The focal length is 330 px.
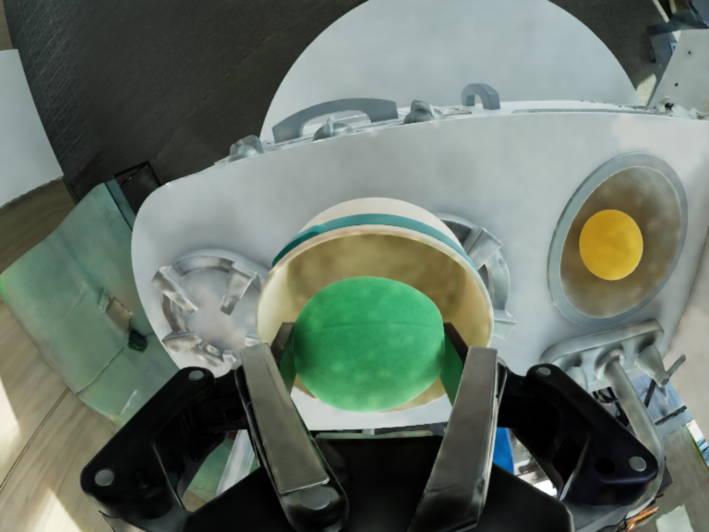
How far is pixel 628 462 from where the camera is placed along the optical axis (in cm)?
4.9

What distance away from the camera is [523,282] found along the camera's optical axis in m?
0.24

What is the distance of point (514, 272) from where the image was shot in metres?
0.23

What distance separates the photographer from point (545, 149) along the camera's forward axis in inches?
7.32

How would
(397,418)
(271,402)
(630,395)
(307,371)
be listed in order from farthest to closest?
(397,418), (630,395), (307,371), (271,402)

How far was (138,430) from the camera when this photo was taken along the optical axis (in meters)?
0.07

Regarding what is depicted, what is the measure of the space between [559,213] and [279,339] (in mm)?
208

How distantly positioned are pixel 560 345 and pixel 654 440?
0.13 meters

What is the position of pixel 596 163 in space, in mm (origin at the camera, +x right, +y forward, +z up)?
(174, 184, 74)

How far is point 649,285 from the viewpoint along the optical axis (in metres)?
0.23

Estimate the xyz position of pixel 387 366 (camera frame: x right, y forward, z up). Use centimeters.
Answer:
(1.2, 11.6, -3.6)

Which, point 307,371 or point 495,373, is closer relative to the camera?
point 495,373

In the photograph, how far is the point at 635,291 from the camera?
0.24 m

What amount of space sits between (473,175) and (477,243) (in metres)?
0.05

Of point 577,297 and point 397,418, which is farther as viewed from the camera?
point 397,418

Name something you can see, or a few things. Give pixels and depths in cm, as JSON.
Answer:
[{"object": "green toy fruit", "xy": [364, 367], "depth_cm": 11.5}]

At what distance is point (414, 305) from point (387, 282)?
16 mm

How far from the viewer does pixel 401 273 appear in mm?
209
